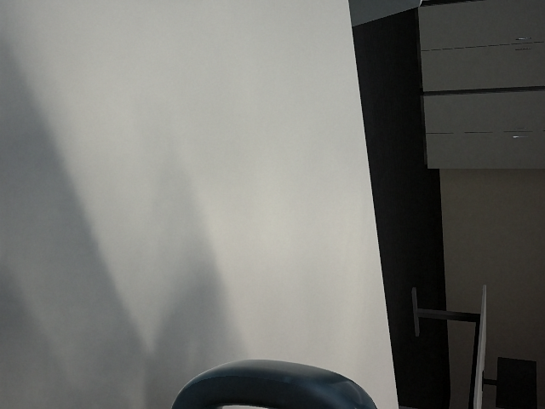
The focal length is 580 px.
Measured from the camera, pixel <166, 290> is twenty-two centimetres away.
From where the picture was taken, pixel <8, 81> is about fifteen centimetres away.
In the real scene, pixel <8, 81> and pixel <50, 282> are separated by six centimetres, point to point.
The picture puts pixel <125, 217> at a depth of twenty centimetres.
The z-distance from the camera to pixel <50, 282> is seventeen centimetres.
